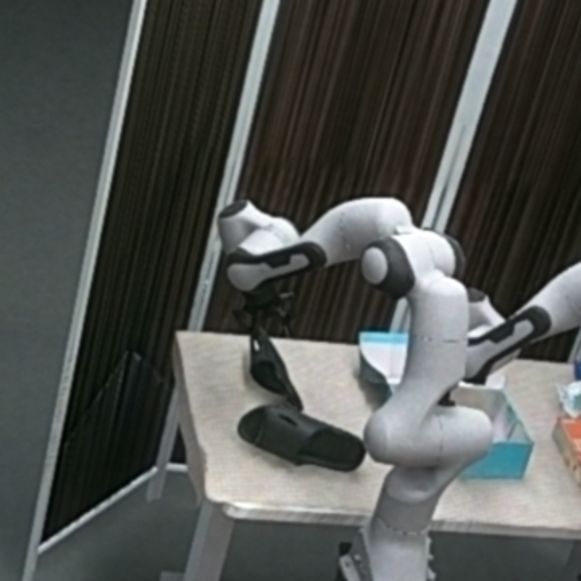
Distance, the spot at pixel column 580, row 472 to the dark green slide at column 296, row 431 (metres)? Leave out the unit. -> 0.66
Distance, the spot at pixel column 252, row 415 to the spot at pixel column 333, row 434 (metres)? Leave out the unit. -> 0.17
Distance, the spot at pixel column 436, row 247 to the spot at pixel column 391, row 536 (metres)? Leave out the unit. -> 0.56
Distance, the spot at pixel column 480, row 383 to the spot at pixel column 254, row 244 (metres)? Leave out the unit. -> 0.59
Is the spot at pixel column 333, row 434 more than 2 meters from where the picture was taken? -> Yep.
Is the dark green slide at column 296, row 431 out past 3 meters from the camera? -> Yep.
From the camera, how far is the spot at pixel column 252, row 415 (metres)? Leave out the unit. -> 3.74
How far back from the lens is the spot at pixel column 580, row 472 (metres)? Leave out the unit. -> 3.92
